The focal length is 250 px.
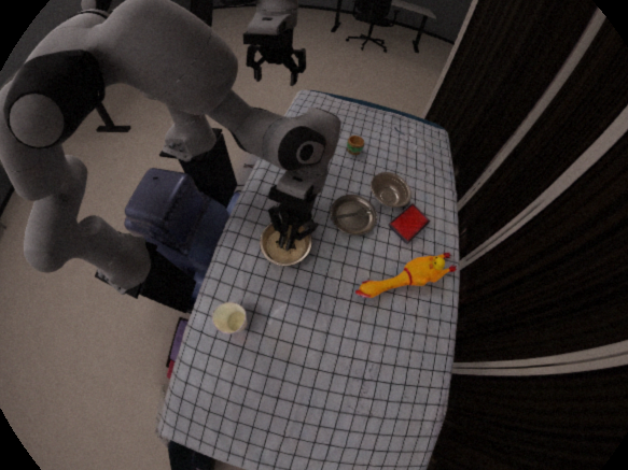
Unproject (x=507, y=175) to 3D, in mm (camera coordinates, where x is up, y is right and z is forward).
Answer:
(271, 863, 858)

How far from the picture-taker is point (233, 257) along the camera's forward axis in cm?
65.1

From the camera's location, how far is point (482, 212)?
1.031m

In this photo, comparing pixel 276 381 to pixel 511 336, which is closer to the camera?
pixel 276 381

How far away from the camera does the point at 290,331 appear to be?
579 millimetres

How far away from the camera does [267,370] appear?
53.3 centimetres

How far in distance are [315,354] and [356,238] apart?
336 mm

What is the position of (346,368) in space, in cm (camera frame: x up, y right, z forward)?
(-32.6, 7.8, 54.7)

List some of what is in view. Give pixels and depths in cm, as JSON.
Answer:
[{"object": "silver metal plate", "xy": [353, 203], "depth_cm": 75.1}, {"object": "white cup", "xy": [232, 312], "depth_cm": 57.9}, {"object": "metal bowl", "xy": [308, 248], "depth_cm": 62.9}, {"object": "rubber chicken", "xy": [409, 276], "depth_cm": 61.4}, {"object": "empty silver bowl", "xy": [394, 193], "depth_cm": 78.0}, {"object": "red flat box", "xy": [410, 222], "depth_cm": 72.1}]

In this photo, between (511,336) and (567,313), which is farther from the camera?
(511,336)

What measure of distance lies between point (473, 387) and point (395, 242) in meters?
0.645

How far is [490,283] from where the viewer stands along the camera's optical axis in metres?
0.786

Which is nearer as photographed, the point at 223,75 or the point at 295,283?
the point at 223,75

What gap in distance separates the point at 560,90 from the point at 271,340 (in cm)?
132.8

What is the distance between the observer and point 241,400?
493 millimetres

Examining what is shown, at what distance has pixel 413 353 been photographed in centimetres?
56.6

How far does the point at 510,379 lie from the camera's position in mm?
518

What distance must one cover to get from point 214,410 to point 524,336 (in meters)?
0.898
